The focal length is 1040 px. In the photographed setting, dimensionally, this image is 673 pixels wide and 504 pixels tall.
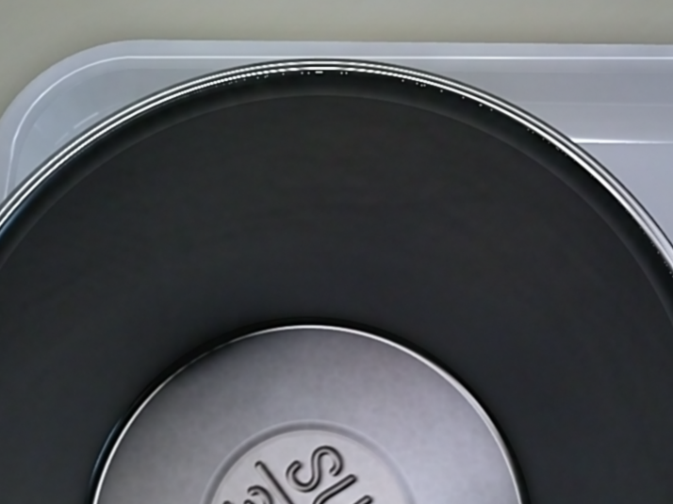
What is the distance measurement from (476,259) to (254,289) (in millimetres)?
42

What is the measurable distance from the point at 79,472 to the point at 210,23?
11.5 centimetres

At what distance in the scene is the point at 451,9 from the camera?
238 millimetres

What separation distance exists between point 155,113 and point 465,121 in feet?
0.116

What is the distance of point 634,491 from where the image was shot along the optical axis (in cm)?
12.6

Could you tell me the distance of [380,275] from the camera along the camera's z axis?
0.545 feet

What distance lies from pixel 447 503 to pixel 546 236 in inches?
2.54

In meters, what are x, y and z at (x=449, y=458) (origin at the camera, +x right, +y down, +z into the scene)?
(0.019, 0.035, 0.179)

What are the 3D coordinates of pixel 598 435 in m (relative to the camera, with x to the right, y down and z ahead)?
(0.035, 0.025, 0.139)

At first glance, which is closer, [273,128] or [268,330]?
[273,128]

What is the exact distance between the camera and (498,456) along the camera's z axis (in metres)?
0.179

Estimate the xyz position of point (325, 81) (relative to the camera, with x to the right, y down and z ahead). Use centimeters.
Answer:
(-0.1, -2.0, 11.9)

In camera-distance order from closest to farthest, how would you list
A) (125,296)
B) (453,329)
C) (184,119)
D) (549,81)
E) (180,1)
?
(184,119), (125,296), (453,329), (549,81), (180,1)

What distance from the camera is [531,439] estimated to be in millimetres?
168

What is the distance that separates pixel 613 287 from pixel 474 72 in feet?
0.343

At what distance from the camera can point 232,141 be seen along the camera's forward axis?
0.127 m

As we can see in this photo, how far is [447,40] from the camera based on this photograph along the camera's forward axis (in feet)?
0.771

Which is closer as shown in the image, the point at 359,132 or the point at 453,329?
the point at 359,132

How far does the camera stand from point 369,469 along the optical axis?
0.177 metres

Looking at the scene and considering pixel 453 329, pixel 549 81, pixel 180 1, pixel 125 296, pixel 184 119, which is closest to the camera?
pixel 184 119

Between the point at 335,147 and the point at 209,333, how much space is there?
2.38 inches

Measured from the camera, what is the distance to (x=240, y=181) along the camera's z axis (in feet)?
0.448

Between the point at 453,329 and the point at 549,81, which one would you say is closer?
the point at 453,329
